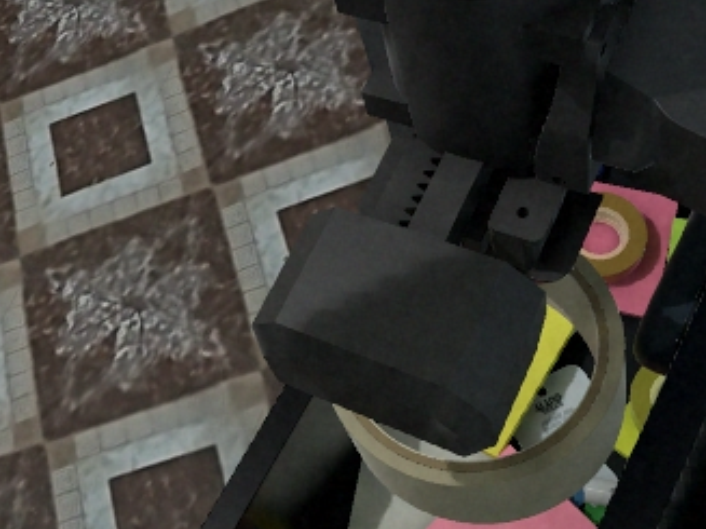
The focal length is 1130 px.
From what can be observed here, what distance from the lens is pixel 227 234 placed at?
100.0cm

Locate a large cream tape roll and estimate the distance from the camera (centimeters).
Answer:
[566, 469], 33.9 centimeters

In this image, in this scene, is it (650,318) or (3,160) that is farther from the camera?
(3,160)

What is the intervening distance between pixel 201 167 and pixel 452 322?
0.806 m

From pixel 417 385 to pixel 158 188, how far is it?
32.06 inches

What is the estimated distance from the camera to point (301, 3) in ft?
3.650

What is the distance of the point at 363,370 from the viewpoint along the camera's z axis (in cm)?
25.7

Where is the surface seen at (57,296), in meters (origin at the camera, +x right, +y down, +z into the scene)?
(-0.268, 0.030, 1.001)

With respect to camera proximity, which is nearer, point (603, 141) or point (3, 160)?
point (603, 141)

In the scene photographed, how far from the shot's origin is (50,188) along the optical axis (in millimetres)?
1061

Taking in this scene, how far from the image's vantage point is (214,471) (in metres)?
0.896

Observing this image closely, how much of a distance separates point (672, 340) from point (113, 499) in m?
0.605

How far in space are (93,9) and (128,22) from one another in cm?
4.9

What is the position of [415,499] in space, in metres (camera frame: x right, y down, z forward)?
(0.019, 0.073, 0.359)

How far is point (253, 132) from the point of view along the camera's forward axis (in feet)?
3.437

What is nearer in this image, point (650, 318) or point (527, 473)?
point (527, 473)

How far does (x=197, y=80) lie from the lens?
1090 mm

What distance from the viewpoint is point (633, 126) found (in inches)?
9.81
